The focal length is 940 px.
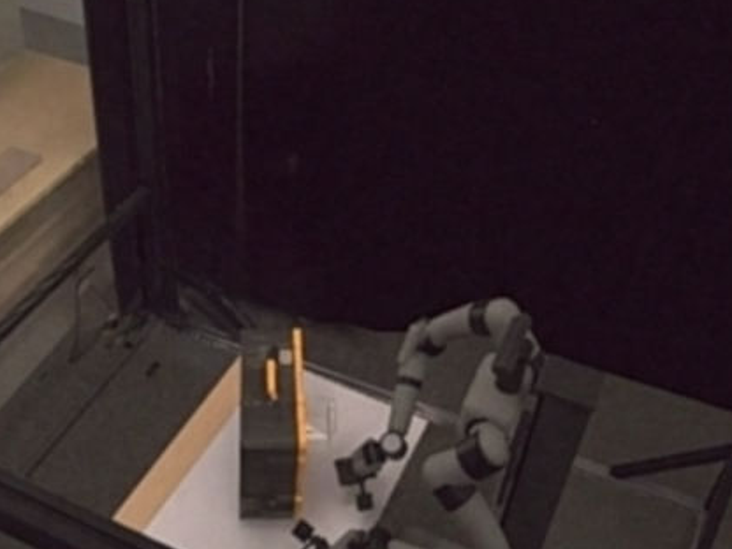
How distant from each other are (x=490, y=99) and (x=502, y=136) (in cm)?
17.8

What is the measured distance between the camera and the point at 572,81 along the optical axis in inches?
121.75

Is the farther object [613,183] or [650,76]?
[613,183]

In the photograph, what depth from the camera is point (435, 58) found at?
3.037 meters

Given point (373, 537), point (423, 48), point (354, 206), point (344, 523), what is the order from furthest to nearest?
point (354, 206)
point (423, 48)
point (344, 523)
point (373, 537)

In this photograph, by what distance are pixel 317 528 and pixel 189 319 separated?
154.3cm

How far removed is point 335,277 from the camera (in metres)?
3.683

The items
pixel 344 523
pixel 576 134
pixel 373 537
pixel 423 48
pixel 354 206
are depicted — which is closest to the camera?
pixel 373 537

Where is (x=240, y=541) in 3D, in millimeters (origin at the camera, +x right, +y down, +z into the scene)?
(-315, 664, 2368)

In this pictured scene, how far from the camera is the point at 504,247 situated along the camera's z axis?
140.72 inches

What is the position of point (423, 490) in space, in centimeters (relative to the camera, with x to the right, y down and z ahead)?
(19.4, 73.5, 326.3)

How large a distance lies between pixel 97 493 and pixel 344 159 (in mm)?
1416

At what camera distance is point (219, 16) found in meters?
3.120

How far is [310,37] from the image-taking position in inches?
119.74

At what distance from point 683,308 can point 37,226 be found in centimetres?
235.2

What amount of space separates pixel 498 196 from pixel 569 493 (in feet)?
3.495

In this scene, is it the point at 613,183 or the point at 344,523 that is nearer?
the point at 344,523

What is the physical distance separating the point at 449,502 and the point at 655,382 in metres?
1.910

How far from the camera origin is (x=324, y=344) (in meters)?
3.736

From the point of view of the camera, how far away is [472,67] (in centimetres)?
308.2

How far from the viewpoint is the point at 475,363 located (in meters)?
3.737

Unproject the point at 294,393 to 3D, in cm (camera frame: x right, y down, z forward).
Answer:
(-17.7, 29.3, 233.5)

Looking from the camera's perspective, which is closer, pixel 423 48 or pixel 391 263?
pixel 423 48
